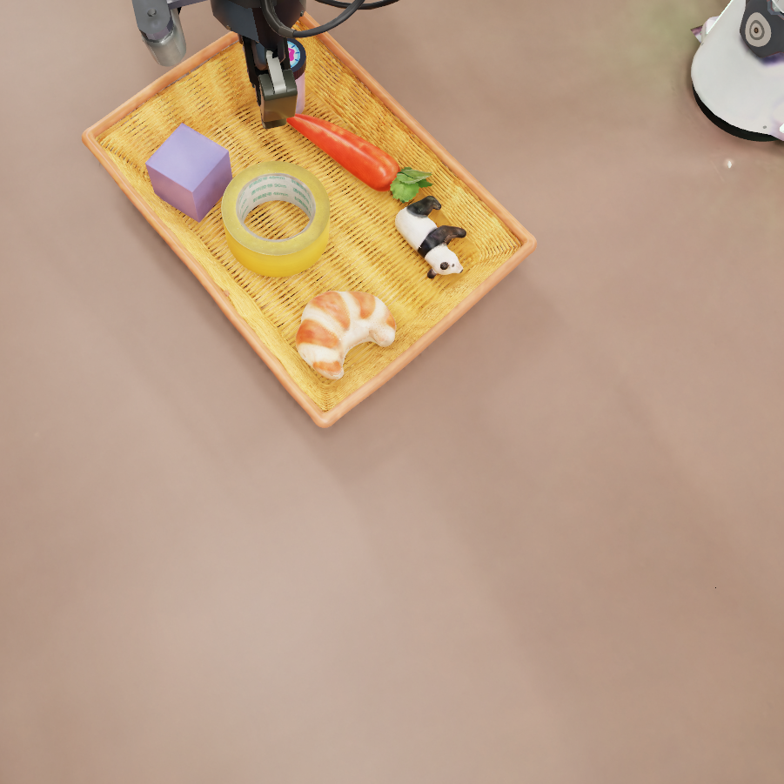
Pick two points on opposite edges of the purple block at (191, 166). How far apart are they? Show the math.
True size ≈ 8.3 cm
Opposite edges: (168, 203), (209, 139)
Size in pixels = sqrt((209 - 168)^2 + (203 - 139)^2) = 76 px
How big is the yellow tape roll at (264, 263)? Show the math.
True size ≈ 12.1 cm
Opposite edges: (275, 160), (275, 277)
Size in pixels = 277 - 160 = 117 px
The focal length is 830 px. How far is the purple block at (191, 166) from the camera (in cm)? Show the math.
Depth = focal length * true size / size in pixels = 830 * 8.3 / 76 = 90.6 cm
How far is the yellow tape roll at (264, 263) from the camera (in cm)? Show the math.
Depth = focal length * true size / size in pixels = 830 * 12.1 / 117 = 85.8 cm
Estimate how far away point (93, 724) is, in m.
0.71
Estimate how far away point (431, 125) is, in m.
0.95
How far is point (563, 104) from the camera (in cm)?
97.0
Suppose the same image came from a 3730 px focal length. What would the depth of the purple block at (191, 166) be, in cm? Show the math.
Depth = focal length * true size / size in pixels = 3730 * 8.3 / 76 = 407.4 cm
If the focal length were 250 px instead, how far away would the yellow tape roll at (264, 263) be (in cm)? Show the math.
Depth = focal length * true size / size in pixels = 250 * 12.1 / 117 = 25.9 cm
